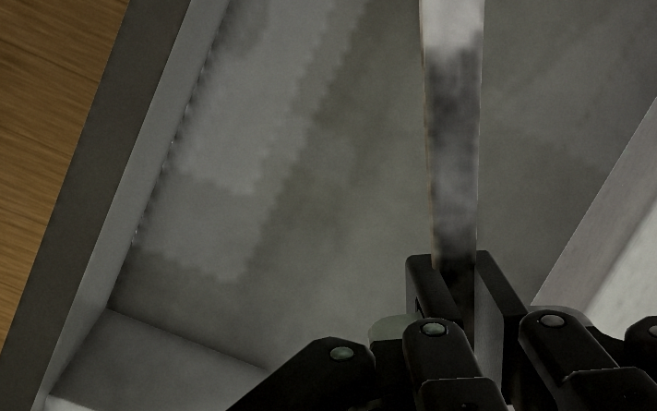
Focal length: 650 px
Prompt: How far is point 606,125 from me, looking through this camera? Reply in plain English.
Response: Its depth is about 366mm.

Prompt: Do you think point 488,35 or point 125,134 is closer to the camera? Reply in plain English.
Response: Point 125,134 is closest.

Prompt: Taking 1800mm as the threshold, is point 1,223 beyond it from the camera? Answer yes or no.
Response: no

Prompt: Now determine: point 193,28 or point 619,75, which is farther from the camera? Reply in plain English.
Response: Looks like point 619,75.

